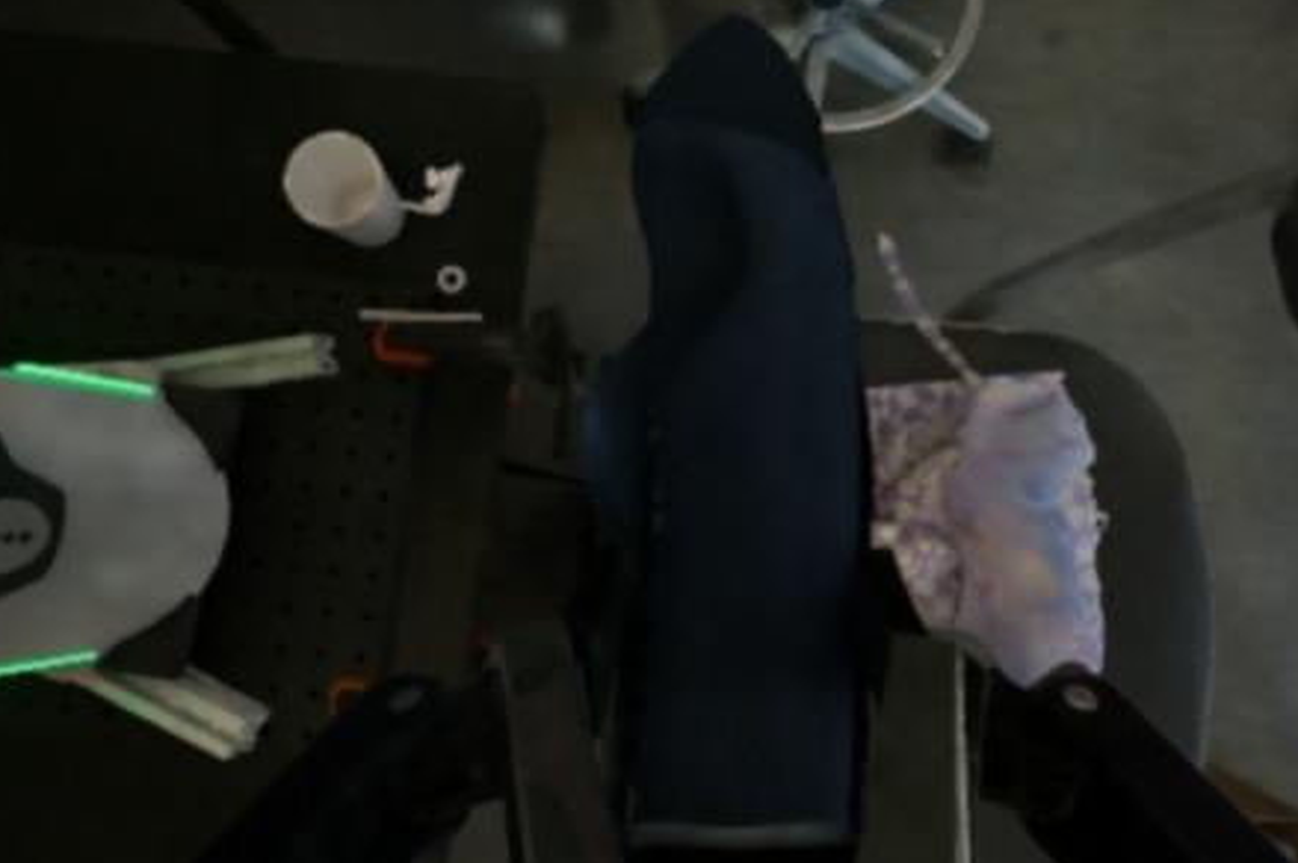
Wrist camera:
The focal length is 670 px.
To grasp the white cup at (332,169), the gripper must open about 5.9 cm.
Along the camera's viewing axis, the white cup at (332,169) is 43.4 cm out.
